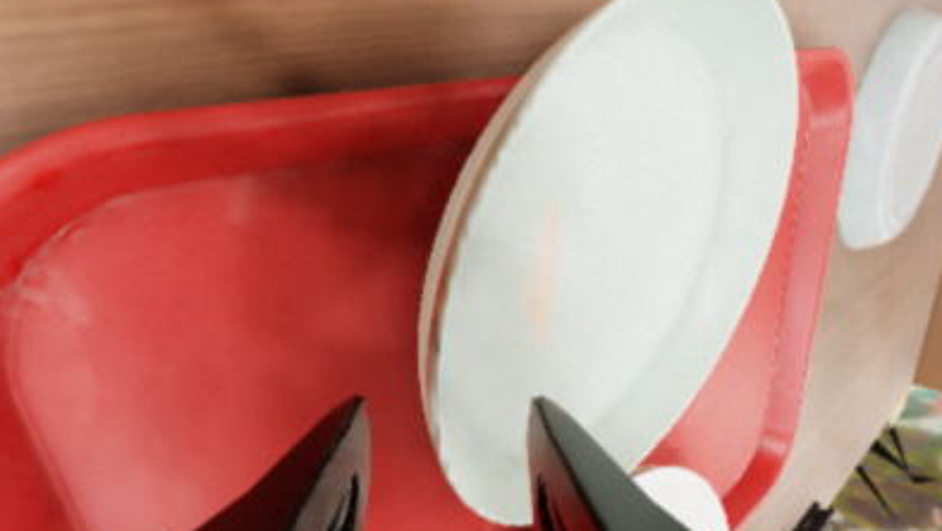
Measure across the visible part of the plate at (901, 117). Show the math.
True size ~ 16.6 cm
Endpoints: (880, 243), (920, 5)
Size in pixels = sqrt((920 - 880)**2 + (243 - 5)**2) = 241 px
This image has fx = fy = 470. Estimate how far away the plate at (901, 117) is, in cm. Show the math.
Depth = focal length * true size / size in pixels = 470 * 16.6 / 241 = 32.4 cm
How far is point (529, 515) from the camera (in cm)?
16.6
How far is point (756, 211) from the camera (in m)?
0.206
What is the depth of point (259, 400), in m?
0.121
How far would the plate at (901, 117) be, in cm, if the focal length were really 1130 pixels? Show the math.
Depth = focal length * true size / size in pixels = 1130 * 16.6 / 241 = 77.8 cm
